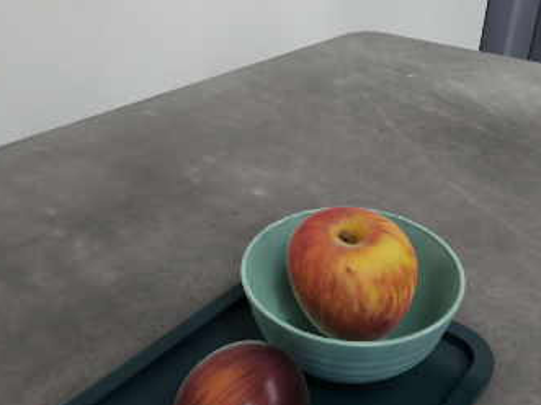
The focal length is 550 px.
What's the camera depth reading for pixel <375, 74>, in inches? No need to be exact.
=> 31
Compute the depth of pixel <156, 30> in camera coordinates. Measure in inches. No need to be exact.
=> 27
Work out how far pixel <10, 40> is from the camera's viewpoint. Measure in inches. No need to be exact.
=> 22
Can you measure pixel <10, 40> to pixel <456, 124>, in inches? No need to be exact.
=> 19
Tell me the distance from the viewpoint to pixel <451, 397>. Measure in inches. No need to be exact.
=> 11
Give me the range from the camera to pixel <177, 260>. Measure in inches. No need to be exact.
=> 16
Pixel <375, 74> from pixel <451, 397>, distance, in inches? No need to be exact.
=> 23
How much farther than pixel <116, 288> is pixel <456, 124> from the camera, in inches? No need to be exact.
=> 9
